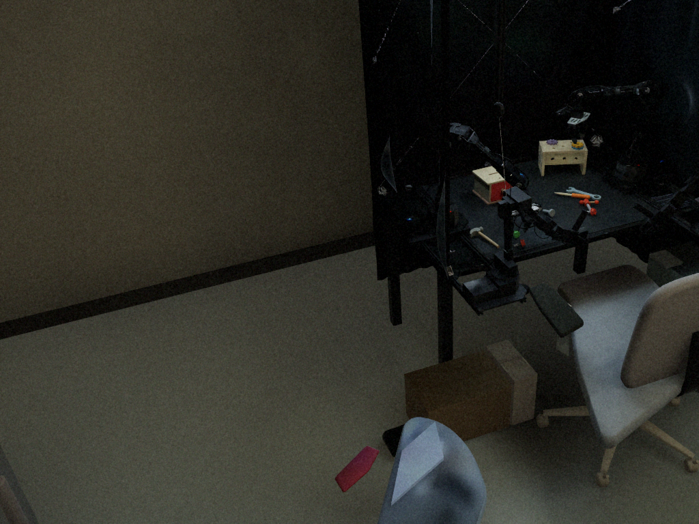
Between the cardboard box at pixel x=465, y=403 and the spot at x=510, y=121, the nearer to the camera turns out to be the cardboard box at pixel x=465, y=403.
Between the spot at x=231, y=267 and the spot at x=678, y=213, the one closer to the camera is the spot at x=678, y=213.
The distance between the camera and the spot at x=252, y=170 comes out to 3.92 m.
The camera sees the spot at x=434, y=11 at a depth of 3.01 m.
Relative to the camera, the spot at x=295, y=254 sits at a depth of 4.28 m.
